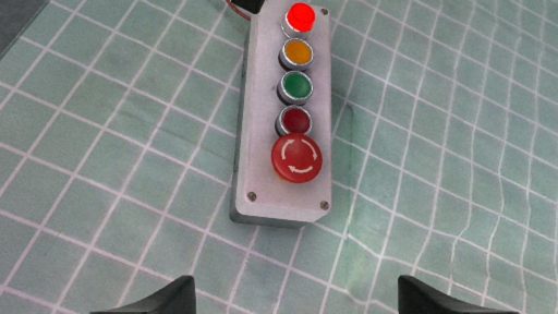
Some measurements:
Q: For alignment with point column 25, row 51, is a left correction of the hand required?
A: yes
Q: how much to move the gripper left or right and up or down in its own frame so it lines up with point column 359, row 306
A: right 0.06 m / down 0.08 m
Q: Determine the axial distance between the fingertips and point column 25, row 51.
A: roughly 0.16 m
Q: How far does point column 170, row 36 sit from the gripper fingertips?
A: roughly 0.28 m
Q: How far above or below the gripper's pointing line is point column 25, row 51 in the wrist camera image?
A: up 0.13 m
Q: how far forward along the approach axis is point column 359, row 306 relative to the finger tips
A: roughly 0.13 m
